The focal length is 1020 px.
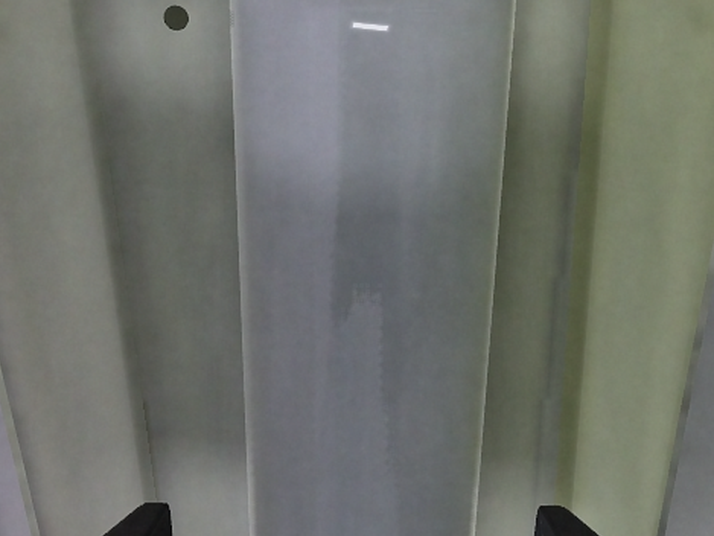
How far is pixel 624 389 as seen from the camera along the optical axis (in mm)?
144

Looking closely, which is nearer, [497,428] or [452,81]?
[452,81]

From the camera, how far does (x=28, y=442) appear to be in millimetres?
118

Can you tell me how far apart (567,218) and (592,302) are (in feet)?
0.050

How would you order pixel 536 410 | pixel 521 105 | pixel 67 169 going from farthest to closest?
pixel 536 410, pixel 521 105, pixel 67 169

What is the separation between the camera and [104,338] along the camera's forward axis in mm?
162

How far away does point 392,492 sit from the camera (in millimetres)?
150

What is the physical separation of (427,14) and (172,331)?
3.28 inches

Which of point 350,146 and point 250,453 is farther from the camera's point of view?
point 250,453

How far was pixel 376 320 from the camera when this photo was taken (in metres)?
0.138

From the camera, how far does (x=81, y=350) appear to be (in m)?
0.146

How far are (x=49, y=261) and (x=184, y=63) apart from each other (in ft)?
0.146

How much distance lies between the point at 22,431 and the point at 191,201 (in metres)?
0.063

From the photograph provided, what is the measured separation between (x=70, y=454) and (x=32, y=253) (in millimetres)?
29

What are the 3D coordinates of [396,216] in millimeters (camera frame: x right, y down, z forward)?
(5, -7, 132)

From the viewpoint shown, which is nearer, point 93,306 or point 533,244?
point 93,306

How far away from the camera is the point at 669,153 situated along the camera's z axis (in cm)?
12.4

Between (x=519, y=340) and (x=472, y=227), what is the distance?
0.051 metres

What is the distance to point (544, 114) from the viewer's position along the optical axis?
0.167 metres

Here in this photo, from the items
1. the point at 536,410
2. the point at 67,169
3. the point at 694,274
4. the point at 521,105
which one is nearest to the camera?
the point at 694,274

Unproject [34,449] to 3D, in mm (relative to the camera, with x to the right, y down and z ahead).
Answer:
(-38, 21, 120)

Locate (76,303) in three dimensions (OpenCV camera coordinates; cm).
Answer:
(-4.0, 0.5, 14.5)

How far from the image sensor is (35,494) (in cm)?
12.0
